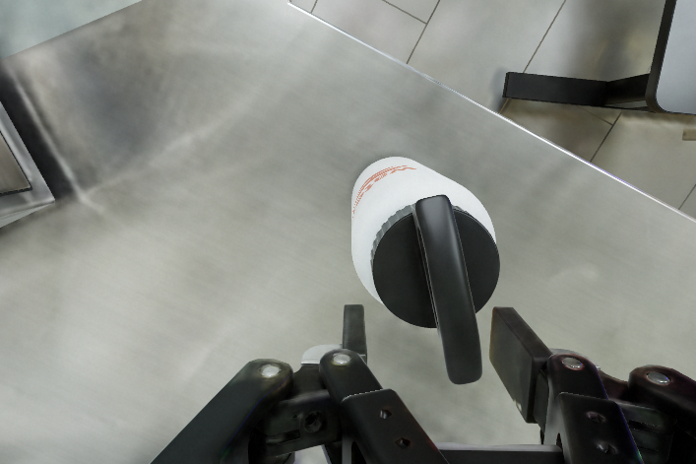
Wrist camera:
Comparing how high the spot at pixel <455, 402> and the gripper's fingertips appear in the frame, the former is lower.
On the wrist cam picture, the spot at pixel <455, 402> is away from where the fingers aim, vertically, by 243 mm down.
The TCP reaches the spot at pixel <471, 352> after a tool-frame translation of 26 mm right, 26 mm down and 29 mm forward.
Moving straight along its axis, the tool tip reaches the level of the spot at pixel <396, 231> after 71 mm.
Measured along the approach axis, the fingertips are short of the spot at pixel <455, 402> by 305 mm.
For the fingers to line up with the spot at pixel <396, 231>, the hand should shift 4 mm left.
